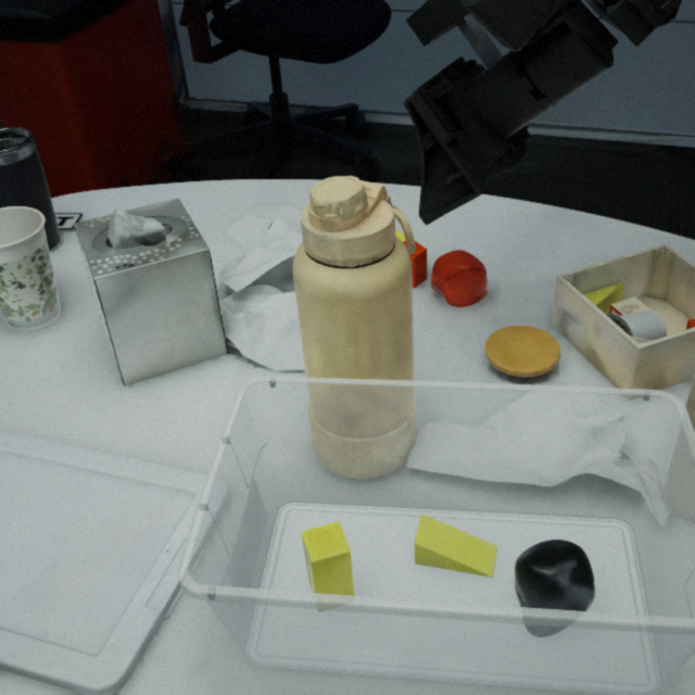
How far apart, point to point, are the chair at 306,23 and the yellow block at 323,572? about 2032 mm
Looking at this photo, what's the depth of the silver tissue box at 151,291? about 782 mm
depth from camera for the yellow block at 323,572 about 583 mm
